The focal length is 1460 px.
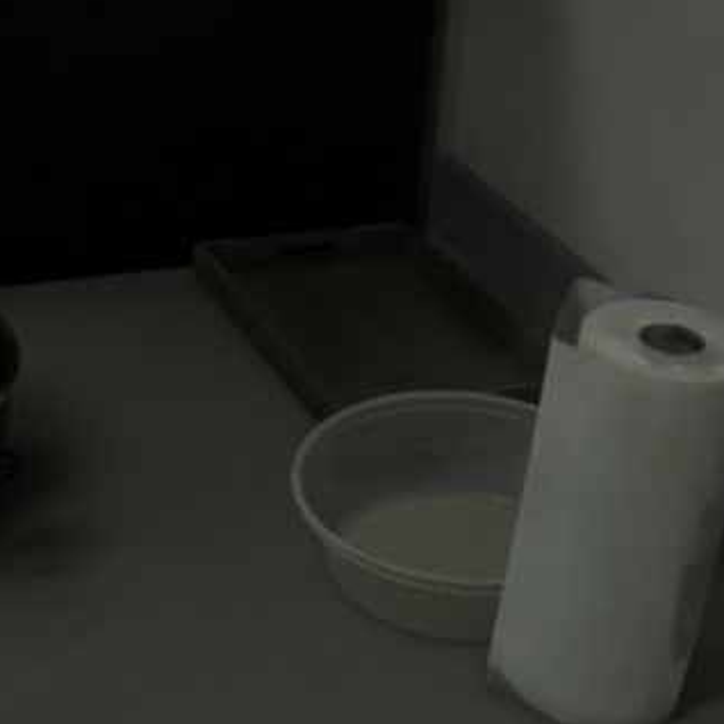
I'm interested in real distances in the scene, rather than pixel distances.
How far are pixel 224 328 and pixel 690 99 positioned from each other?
0.506 metres

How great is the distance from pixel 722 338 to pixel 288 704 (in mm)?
381

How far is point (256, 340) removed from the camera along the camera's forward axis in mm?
1429

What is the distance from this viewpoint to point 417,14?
5.423ft

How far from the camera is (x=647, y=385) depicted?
0.854 meters

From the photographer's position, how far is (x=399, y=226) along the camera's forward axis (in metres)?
1.637

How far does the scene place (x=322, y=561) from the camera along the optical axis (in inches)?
44.74

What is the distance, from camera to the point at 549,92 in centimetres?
150.1

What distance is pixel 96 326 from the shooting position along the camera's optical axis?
1.455 metres

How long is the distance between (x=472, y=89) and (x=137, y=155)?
0.372 metres

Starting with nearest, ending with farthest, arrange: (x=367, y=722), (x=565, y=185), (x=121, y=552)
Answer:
(x=367, y=722) → (x=121, y=552) → (x=565, y=185)

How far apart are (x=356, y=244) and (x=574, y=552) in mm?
754

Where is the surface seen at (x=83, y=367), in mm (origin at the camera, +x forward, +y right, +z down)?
(1382, -253, 7)

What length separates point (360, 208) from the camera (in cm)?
173.8

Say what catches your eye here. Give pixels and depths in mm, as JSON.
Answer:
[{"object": "white paper towel roll", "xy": [665, 379], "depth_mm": 850}]

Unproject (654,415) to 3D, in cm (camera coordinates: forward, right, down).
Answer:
(86.0, 17.5, 3.2)

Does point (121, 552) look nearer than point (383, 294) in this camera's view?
Yes
